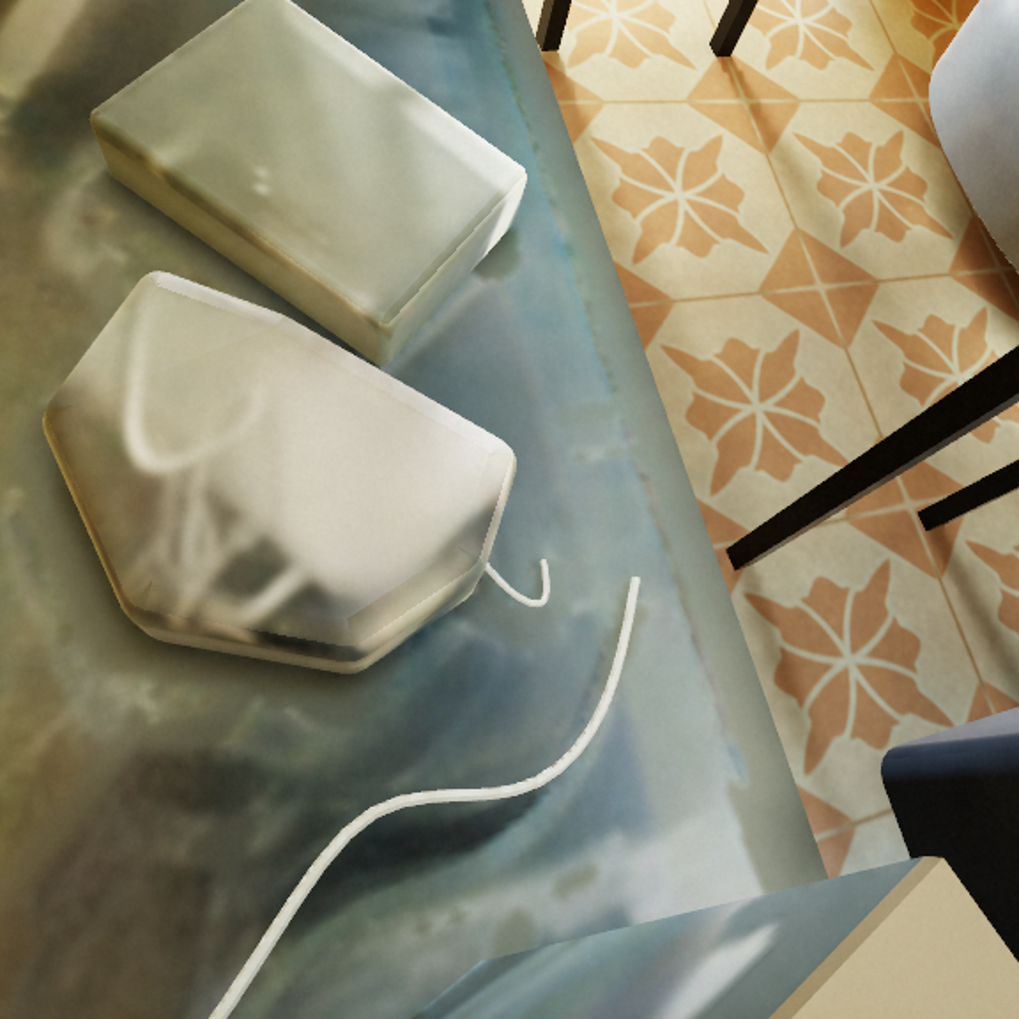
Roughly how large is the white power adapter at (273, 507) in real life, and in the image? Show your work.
Actual size ≈ 17.3 cm
Endpoints: (61, 385), (450, 609)
Size in pixels = √((450 - 61)² + (609 - 385)²) = 449 px
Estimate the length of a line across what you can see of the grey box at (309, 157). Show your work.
Actual size ≈ 12.8 cm
Endpoints: (234, 263), (377, 63)
Size in pixels = √((377 - 234)² + (263 - 63)²) = 246 px
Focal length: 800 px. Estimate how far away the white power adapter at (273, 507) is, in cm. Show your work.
Distance = focal length × actual size / size in pixels = 800 × 17.3 / 449 = 30.8 cm
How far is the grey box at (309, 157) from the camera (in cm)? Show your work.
Distance = focal length × actual size / size in pixels = 800 × 12.8 / 246 = 41.6 cm
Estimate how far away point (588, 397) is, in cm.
41.7
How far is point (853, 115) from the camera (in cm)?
116.6
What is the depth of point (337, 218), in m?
0.372
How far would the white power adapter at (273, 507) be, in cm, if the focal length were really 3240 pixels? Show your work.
Distance = focal length × actual size / size in pixels = 3240 × 17.3 / 449 = 124.8 cm
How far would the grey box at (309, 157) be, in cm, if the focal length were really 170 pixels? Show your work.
Distance = focal length × actual size / size in pixels = 170 × 12.8 / 246 = 8.8 cm
